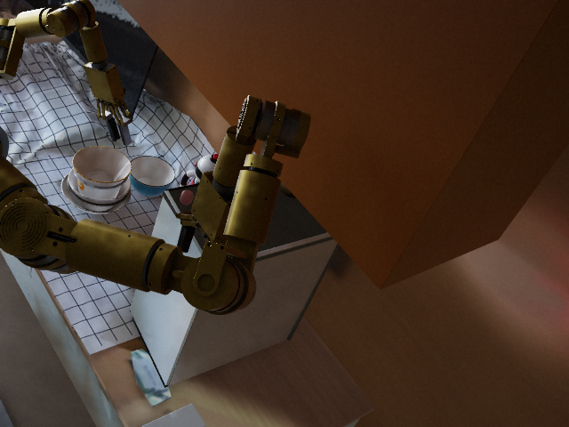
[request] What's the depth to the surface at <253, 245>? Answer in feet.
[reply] 3.4 feet
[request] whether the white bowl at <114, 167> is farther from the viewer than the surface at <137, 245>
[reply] Yes
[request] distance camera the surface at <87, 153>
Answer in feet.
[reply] 6.2 feet
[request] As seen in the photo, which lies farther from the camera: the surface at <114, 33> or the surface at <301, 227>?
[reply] The surface at <114, 33>
